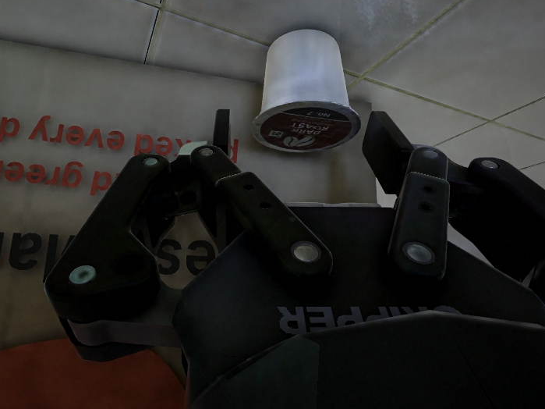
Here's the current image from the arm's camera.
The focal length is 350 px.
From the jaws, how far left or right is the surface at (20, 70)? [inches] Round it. 5 inches to the left, roughly.
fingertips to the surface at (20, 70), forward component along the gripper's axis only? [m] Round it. Something like 0.02 meters.
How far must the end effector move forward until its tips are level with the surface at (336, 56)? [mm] 9 millimeters in the pointing direction.
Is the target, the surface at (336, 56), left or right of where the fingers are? Right, that's it.
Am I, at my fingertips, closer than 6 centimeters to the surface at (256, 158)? Yes
